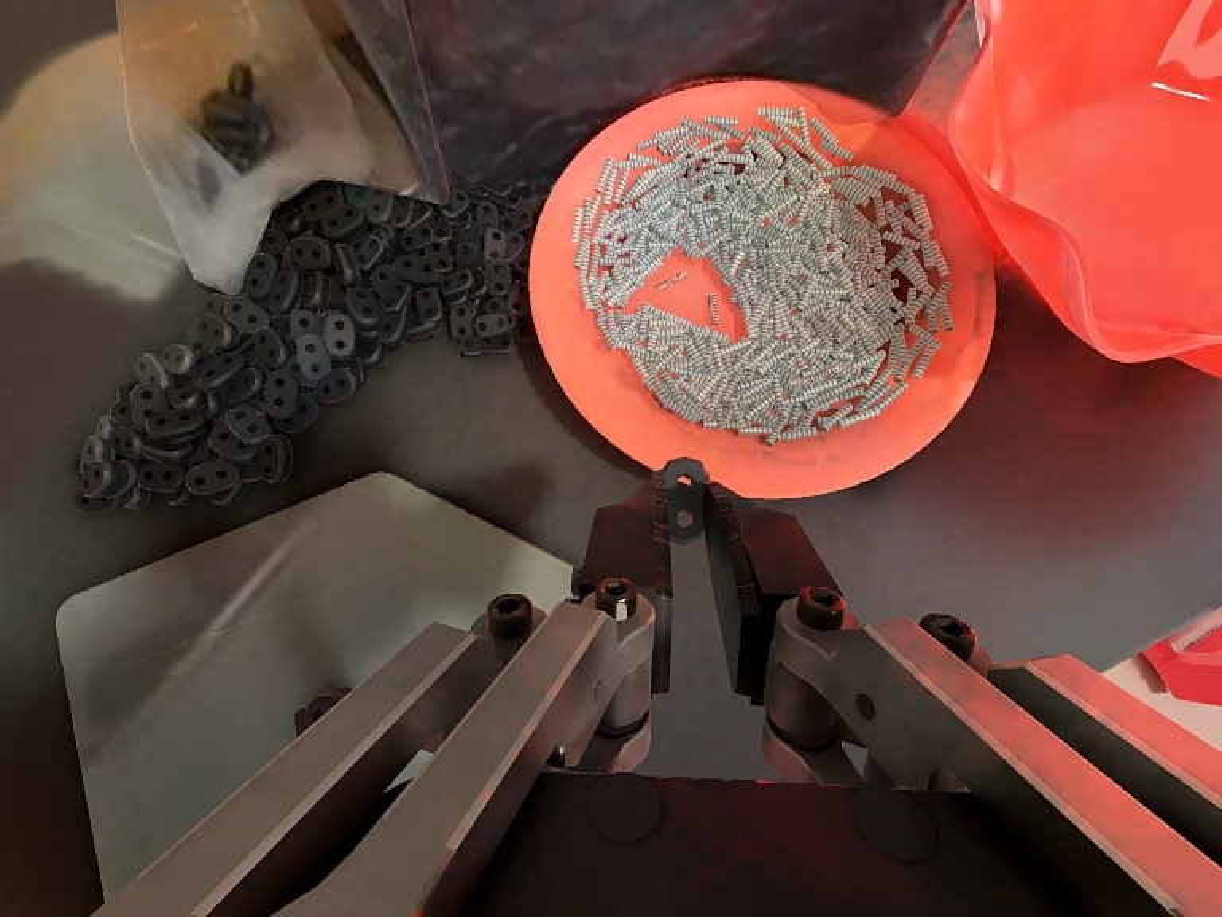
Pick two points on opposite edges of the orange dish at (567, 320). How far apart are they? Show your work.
Actual size ≈ 19.9 cm
Opposite edges: (539, 216), (983, 366)
Apparent size = √((983 − 539)² + (366 − 216)²) = 469 px
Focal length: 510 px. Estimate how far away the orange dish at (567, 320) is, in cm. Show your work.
Distance from the camera = focal length × actual size ÷ apparent size = 510 × 19.9 ÷ 469 = 21.6 cm
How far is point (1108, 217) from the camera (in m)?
0.236
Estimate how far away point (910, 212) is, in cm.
23.1
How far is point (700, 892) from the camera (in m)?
0.035
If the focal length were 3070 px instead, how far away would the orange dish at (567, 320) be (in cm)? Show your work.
Distance from the camera = focal length × actual size ÷ apparent size = 3070 × 19.9 ÷ 469 = 130.3 cm
